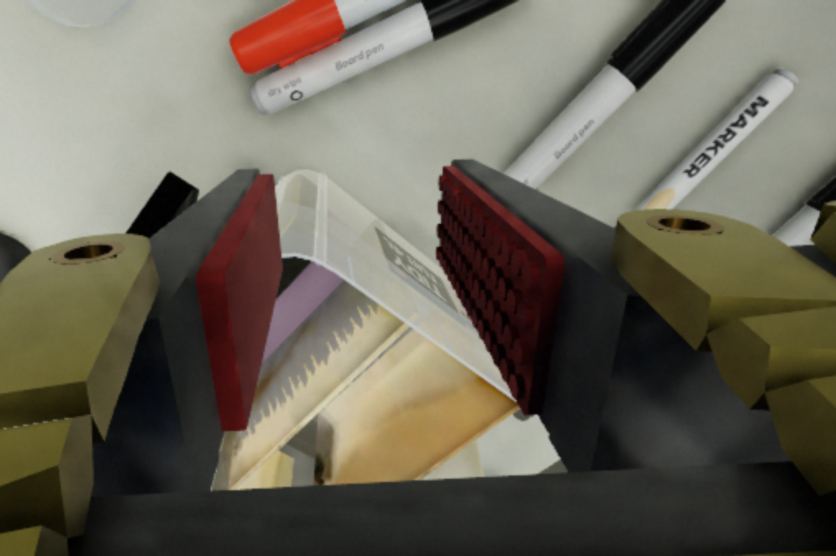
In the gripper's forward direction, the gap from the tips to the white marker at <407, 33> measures 14.2 centimeters.
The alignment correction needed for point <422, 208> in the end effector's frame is 4.6 centimeters to the right and 4.3 centimeters down.
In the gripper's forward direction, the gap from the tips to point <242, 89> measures 16.4 centimeters.
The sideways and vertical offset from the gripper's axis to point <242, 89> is 4.8 centimeters to the left and 1.9 centimeters up.
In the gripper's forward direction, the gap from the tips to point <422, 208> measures 17.5 centimeters.
